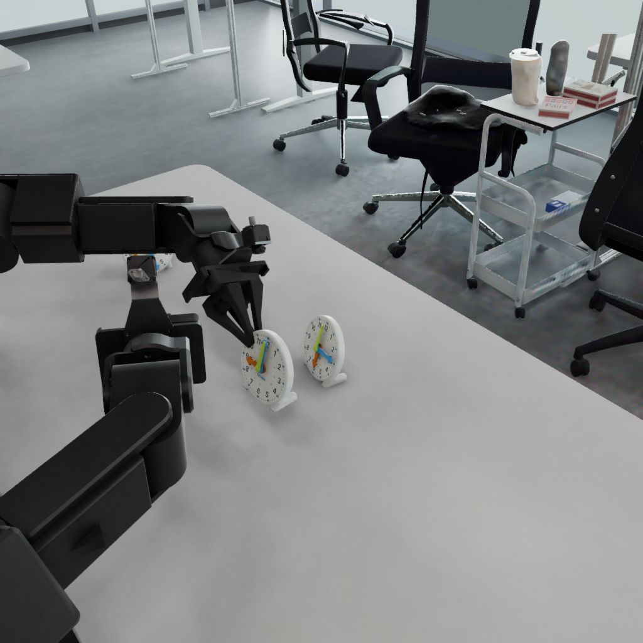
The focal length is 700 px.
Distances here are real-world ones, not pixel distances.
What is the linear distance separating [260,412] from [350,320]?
0.809ft

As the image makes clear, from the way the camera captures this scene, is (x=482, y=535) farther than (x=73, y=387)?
No

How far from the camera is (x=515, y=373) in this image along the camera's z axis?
1.005 meters

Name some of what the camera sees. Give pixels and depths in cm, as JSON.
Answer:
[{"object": "white teaching clock", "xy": [272, 372], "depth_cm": 85.2}]

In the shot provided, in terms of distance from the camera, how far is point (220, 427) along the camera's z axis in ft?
3.058

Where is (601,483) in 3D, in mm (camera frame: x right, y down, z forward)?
(335, 193, 838)

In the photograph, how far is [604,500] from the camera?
0.817 m

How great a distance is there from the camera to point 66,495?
0.487 m

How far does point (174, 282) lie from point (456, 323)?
19.28 inches

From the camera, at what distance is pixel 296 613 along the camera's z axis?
0.711 meters

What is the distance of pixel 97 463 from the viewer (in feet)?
1.671

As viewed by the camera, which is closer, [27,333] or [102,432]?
[102,432]

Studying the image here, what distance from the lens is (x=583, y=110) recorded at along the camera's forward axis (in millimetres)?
2093

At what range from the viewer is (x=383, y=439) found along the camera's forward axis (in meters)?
0.907

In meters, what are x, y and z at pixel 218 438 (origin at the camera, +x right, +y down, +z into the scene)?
(-0.135, 0.153, 0.915)

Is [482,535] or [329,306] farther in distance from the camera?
[329,306]

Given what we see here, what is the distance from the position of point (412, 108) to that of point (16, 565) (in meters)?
2.468

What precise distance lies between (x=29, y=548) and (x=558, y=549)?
0.559m
